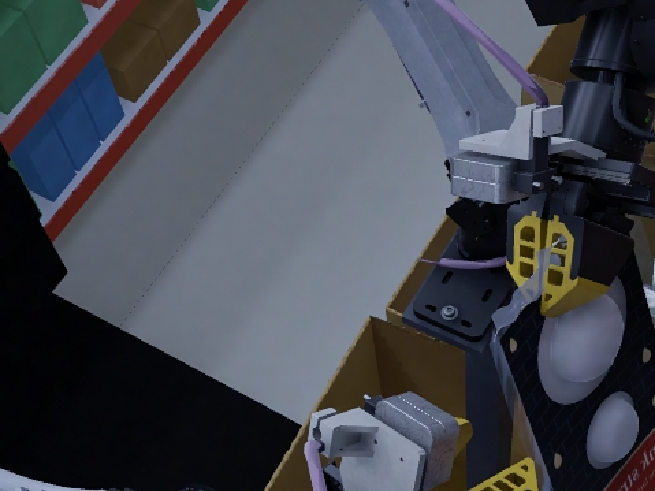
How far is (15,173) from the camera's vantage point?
2059mm

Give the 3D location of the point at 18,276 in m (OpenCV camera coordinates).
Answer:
(-0.629, 0.064, 2.251)

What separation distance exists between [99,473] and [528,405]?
5.067ft

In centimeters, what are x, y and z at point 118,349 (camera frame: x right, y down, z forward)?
(-42.7, 21.3, 227.8)

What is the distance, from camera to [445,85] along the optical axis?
3.025 feet

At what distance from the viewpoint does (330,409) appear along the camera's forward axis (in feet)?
2.054

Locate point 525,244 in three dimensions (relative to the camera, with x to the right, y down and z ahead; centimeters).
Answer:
(12.2, -0.1, 72.3)

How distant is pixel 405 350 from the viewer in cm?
179.5

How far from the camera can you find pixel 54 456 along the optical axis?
2160 millimetres

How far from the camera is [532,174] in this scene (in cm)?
65.3

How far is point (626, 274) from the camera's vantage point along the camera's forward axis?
30.67 inches

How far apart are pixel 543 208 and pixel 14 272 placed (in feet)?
5.589

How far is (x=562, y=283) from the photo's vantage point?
2.321 feet

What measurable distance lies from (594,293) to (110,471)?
158.0 centimetres

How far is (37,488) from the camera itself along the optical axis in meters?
0.640

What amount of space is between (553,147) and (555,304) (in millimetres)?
106
